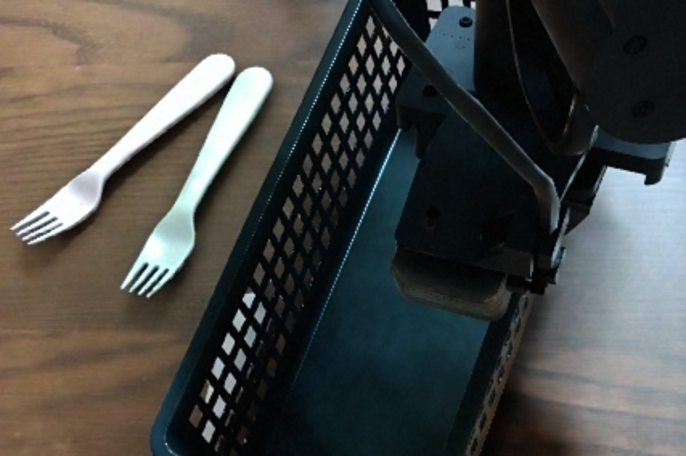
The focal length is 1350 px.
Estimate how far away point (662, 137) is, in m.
0.406
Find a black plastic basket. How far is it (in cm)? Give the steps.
Location: (363, 397)
Edge pixels: (241, 229), (515, 354)
Span in pixels = sqrt((515 - 241)^2 + (354 - 229)^2) = 301 px
Actual span ≈ 13.5 cm
Depth = focal length * actual span / span in pixels = 1350 * 13.5 / 301 = 60.5 cm
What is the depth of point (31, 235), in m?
0.735
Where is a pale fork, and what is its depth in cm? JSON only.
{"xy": [219, 142], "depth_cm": 74.4}
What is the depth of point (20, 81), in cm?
81.8
